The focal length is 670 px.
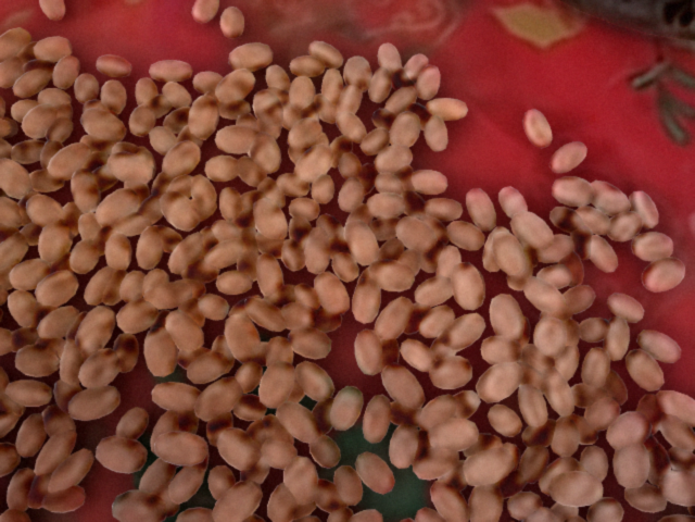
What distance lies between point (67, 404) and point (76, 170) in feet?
0.167

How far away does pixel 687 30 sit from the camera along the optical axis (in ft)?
0.528

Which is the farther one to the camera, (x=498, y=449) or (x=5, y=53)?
(x=5, y=53)

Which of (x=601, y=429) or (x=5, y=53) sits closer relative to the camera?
(x=601, y=429)

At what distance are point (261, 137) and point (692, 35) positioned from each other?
108 mm

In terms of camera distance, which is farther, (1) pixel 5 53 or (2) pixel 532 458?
(1) pixel 5 53

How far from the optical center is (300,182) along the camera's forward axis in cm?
14.8

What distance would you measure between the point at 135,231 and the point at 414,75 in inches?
2.87

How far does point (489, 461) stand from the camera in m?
0.129

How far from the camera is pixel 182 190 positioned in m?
0.147

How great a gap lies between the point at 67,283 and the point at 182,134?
0.041 m

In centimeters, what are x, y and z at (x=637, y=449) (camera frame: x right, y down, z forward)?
(5.7, 3.7, 13.0)

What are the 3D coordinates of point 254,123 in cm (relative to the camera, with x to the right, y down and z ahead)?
(-2.1, -3.1, 15.3)

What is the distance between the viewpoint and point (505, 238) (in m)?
0.141

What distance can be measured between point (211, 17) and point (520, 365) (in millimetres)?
109

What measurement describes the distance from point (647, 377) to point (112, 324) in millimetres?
110

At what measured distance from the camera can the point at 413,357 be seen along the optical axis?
137 millimetres

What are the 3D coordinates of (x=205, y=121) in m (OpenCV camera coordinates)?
(-0.032, -0.031, 0.151)

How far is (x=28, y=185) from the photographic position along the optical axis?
14.7 centimetres

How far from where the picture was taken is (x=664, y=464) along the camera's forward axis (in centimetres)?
13.1

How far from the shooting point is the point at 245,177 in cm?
14.8
